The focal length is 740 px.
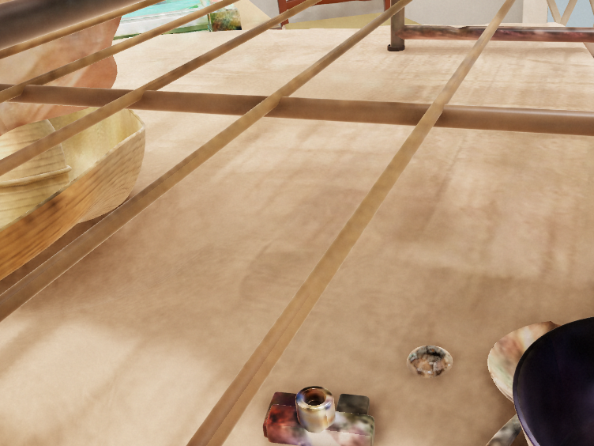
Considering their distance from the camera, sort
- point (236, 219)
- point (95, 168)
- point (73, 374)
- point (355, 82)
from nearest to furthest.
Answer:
point (73, 374) → point (95, 168) → point (236, 219) → point (355, 82)

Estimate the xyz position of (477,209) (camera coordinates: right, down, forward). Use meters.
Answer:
(0.098, -0.008, 0.402)

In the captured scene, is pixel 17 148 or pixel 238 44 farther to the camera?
pixel 17 148

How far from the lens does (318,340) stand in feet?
1.00

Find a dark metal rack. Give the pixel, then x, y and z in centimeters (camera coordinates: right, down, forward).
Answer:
(37,22), at (-8.7, -6.7, 24.6)

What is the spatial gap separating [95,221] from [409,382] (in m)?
0.23

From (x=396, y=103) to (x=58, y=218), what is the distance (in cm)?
26.1

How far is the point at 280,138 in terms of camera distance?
1.721ft

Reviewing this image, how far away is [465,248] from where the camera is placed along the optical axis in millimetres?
366

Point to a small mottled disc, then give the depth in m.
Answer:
(426,358), 0.284 m

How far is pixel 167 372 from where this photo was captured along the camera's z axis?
0.957 ft

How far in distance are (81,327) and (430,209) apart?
7.74 inches

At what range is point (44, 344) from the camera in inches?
11.43

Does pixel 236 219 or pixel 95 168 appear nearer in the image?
pixel 95 168

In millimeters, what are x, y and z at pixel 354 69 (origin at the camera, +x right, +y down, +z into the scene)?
(53, -142, 678)

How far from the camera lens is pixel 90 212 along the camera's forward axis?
1.298 ft

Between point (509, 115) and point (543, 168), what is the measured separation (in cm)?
34.6

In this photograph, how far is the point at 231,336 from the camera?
1.014 ft

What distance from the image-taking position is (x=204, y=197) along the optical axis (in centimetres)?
43.8
